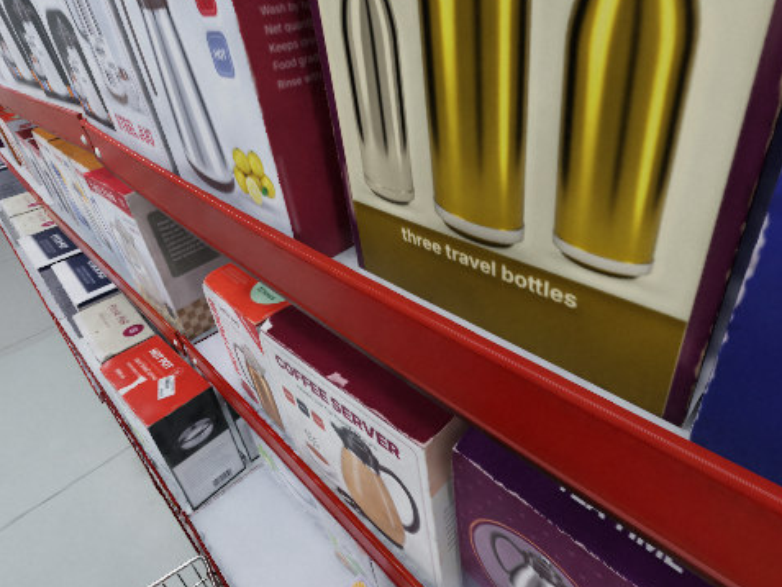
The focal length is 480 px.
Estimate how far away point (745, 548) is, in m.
0.13
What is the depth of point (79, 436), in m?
1.97
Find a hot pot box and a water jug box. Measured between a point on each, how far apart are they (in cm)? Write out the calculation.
Hot pot box: pixel (148, 376), depth ≈ 81.3 cm
Water jug box: pixel (61, 148), depth ≈ 86.1 cm
Gap across the image ≈ 44.1 cm
Depth gap = 86.1 - 81.3 = 4.8 cm
Distance = sqrt(gap across the image^2 + depth gap^2) = sqrt(44.1^2 + 4.8^2) = 44.4 cm
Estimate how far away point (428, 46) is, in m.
0.17
